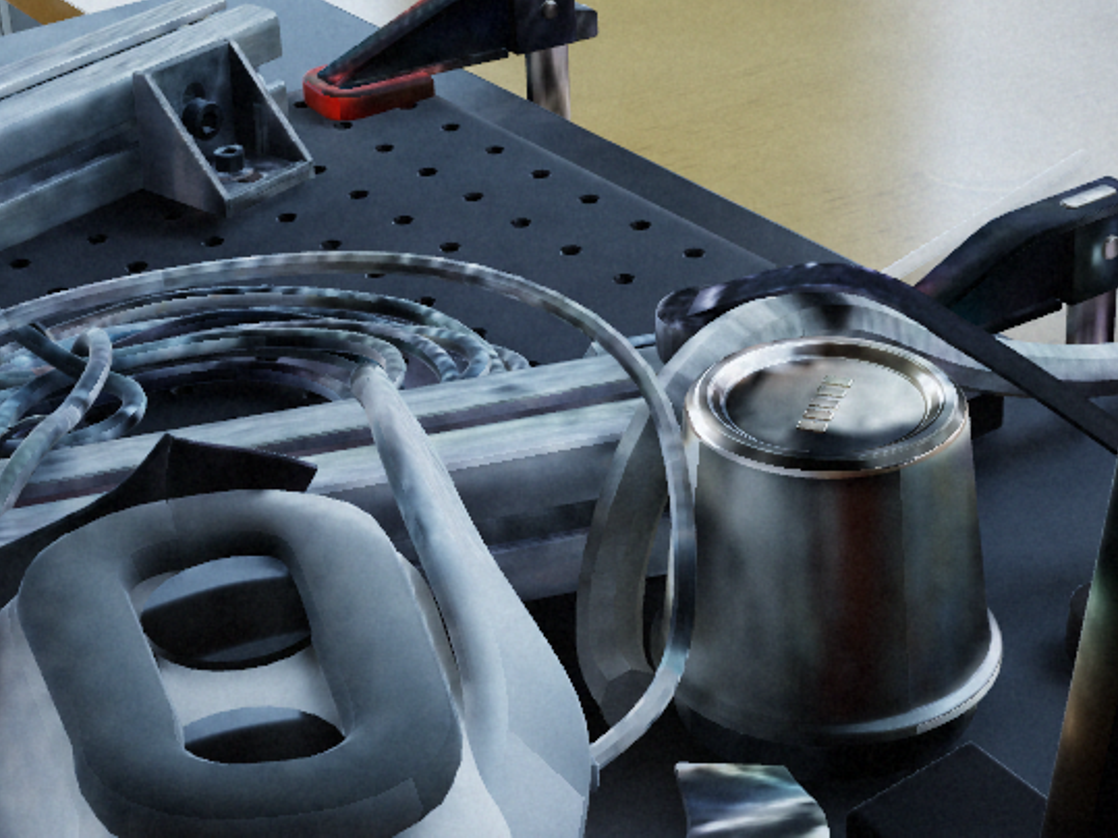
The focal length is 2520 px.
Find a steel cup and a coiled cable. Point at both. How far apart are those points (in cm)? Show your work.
Steel cup: at (816, 569), depth ~ 50.0 cm
Coiled cable: at (86, 357), depth ~ 64.4 cm
Gap in the image plane ~ 17.7 cm
Depth gap = 64.4 - 50.0 = 14.4 cm
Total distance = sqrt(gap in the image plane**2 + depth gap**2) = sqrt(17.7**2 + 14.4**2) = 22.8 cm
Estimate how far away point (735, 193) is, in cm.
108.0
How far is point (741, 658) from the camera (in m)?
0.514
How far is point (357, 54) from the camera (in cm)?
83.6
